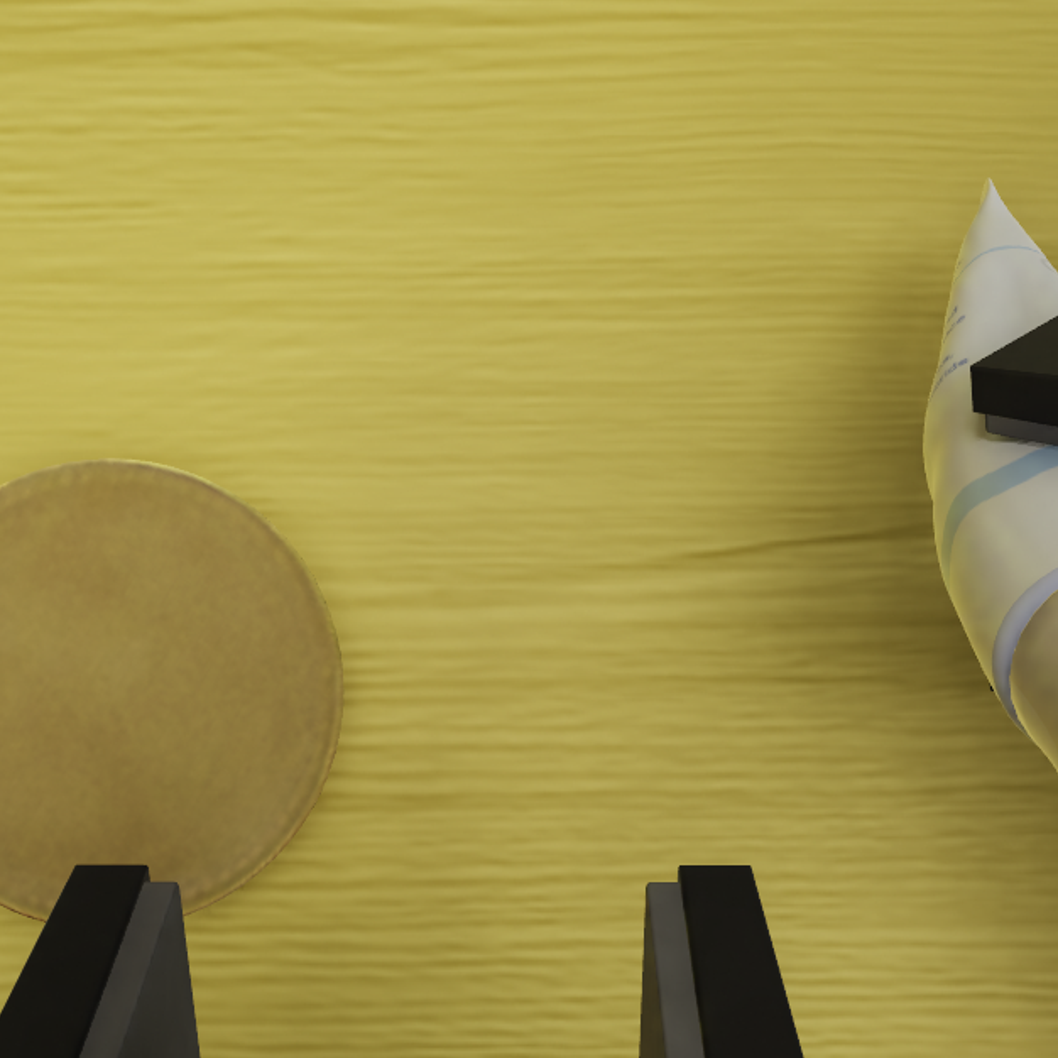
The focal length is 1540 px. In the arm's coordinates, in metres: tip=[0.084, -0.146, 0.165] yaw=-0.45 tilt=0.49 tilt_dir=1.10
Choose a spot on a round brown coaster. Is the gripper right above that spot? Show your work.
Round brown coaster: at (103, 644)
Where the gripper would land: (472, 789)
Offset right in the image: about -0.079 m
Offset up in the image: about 0.030 m
Image right, in the arm's axes = (cos(yaw), sin(yaw)) = (cos(-0.45), sin(-0.45)) = (0.900, -0.435)
Image up, in the arm's axes = (-sin(yaw), cos(yaw)) = (0.435, 0.900)
Move = offset right * image right + offset up * image up = -0.079 * (0.900, -0.435) + 0.030 * (0.435, 0.900) = (-0.058, 0.061) m
Target = tip + move = (0.084, -0.146) + (-0.058, 0.061) = (0.026, -0.085) m
Distance to move = sqrt((-0.058)^2 + 0.061^2) = 0.084 m
Lined up (within 0.02 m)? 0.084 >= 0.02, so no
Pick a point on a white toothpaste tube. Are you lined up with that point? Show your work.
White toothpaste tube: at (1008, 518)
Where the gripper would land: (472, 789)
Offset right in the image: about 0.070 m
Offset up in the image: about 0.048 m
Image right, in the arm's axes = (cos(yaw), sin(yaw)) = (cos(-0.45), sin(-0.45)) = (0.900, -0.435)
Image up, in the arm's axes = (-sin(yaw), cos(yaw)) = (0.435, 0.900)
Move = offset right * image right + offset up * image up = 0.070 * (0.900, -0.435) + 0.048 * (0.435, 0.900) = (0.084, 0.013) m
Target = tip + move = (0.084, -0.146) + (0.084, 0.013) = (0.168, -0.133) m
Distance to move = sqrt(0.084^2 + 0.013^2) = 0.085 m
Lined up (within 0.02 m)? 0.085 >= 0.02, so no
